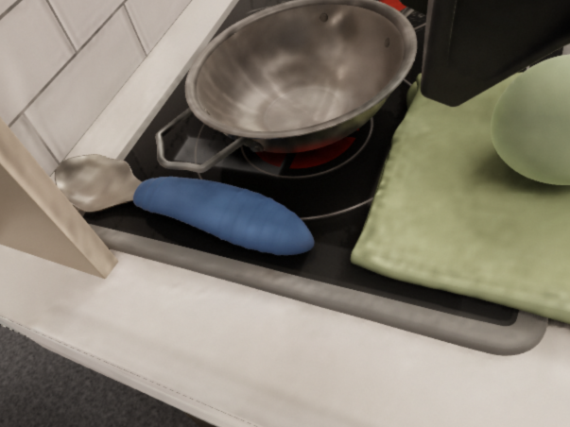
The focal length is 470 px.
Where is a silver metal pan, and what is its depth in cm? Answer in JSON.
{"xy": [309, 62], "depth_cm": 23.7}
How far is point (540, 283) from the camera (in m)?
0.14
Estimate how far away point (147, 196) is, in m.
0.20
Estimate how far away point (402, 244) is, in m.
0.16
